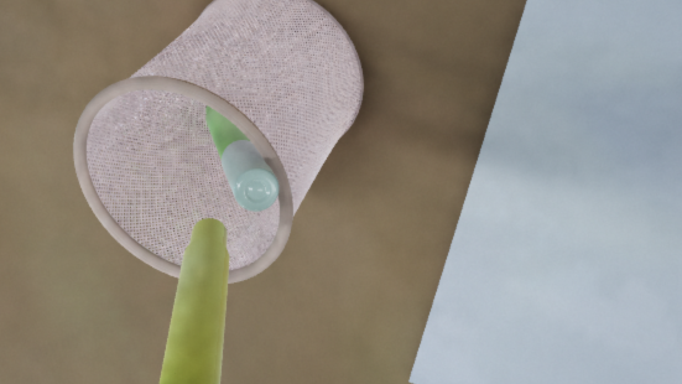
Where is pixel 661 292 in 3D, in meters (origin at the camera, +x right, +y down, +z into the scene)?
(0.133, 0.042, 0.383)

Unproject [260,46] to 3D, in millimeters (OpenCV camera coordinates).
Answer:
(-31, -55, 320)

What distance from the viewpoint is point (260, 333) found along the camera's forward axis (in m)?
0.482

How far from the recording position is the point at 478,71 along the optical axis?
1.161ft

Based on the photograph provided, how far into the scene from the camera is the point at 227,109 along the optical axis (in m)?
0.281

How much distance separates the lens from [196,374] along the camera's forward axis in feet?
0.639

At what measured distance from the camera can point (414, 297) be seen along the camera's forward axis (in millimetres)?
432

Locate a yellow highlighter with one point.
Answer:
(193, 311)

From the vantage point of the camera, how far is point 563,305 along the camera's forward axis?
0.402 m

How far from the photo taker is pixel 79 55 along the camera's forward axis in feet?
1.355

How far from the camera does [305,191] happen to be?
0.324m

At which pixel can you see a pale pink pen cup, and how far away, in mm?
(280, 79), 313 mm

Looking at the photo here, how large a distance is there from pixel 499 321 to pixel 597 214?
7.7 cm
